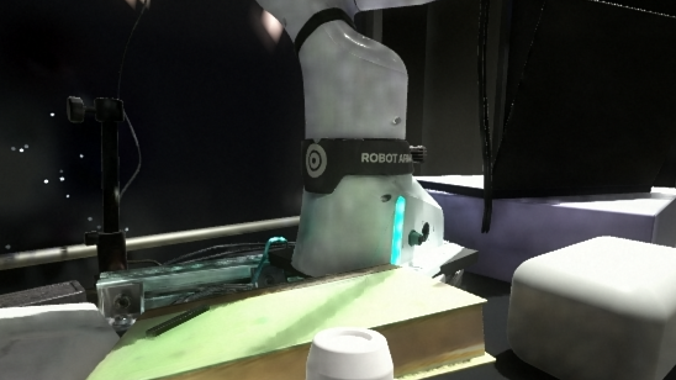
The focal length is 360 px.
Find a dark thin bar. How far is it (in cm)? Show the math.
Pixel: (204, 309)
Edge pixels: (145, 336), (209, 305)
Size in pixels = sqrt((209 - 145)^2 + (336 - 305)^2) = 71 px
Physical size: about 4.9 cm
Depth = focal length * physical size / size in pixels = 360 * 4.9 / 71 = 24.8 cm
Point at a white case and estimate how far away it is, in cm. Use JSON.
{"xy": [605, 291], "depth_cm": 26.0}
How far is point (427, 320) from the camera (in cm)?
20.3
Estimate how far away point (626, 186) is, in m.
0.600
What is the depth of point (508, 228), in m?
0.516
